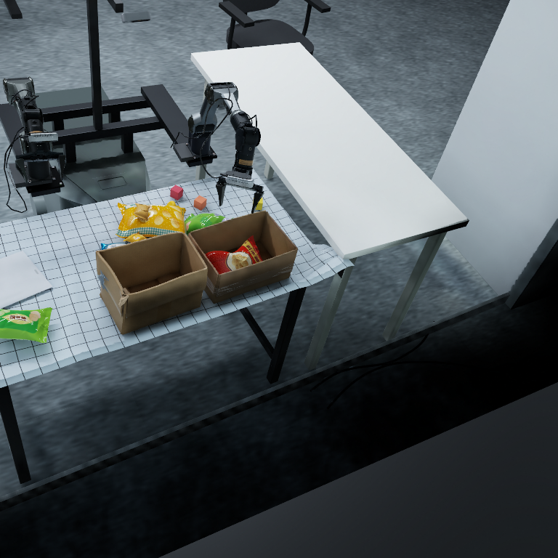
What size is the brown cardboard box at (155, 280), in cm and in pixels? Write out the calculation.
True size ~ 36.1 cm
Edges: (99, 295), (207, 268)
Size in the image = sqrt((207 - 99)**2 + (295 - 268)**2) = 111 px
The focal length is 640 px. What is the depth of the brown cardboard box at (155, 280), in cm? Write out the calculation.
Distance = focal length * true size / size in the image = 640 * 36.1 / 111 = 208.1 cm
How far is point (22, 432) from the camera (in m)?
2.487
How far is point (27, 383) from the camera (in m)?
2.633
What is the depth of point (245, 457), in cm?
257.7
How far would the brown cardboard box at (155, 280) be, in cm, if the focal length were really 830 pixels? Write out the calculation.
Distance = focal length * true size / size in the image = 830 * 36.1 / 111 = 269.9 cm
